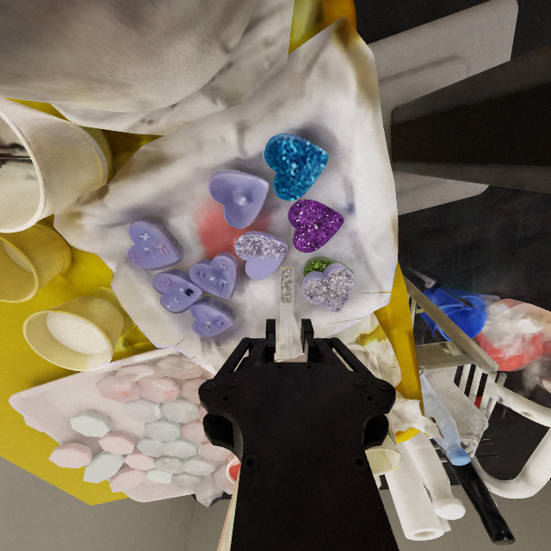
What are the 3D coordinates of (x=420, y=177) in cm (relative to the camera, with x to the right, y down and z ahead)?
(45.1, -30.4, 69.7)

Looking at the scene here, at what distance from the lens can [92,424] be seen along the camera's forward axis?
0.932 ft

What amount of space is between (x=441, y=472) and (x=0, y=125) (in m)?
0.765

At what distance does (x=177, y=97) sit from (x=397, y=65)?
2.622ft

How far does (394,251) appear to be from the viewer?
155 millimetres

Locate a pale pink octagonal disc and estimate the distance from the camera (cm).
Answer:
[114,384], 24.6 cm

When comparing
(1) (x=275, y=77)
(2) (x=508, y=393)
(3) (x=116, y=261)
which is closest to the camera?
(1) (x=275, y=77)

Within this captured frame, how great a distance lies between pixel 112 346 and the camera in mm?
190

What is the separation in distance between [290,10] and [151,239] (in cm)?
14.3

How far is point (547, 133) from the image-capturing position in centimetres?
27.7

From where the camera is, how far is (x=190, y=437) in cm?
30.5

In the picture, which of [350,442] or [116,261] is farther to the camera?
[116,261]

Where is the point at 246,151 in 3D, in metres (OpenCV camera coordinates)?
(-0.017, -0.074, 0.133)

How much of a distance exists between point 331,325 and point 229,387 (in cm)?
10.8

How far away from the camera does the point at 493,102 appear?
0.332m

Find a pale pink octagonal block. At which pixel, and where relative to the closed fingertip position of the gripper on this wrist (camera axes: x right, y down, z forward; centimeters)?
(119, 445), offset (-22.5, 19.4, 13.7)

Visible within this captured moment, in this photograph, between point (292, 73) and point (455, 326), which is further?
point (455, 326)

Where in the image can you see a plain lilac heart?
(225, 189)

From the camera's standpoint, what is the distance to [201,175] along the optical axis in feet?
0.472

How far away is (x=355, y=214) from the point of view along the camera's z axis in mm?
154
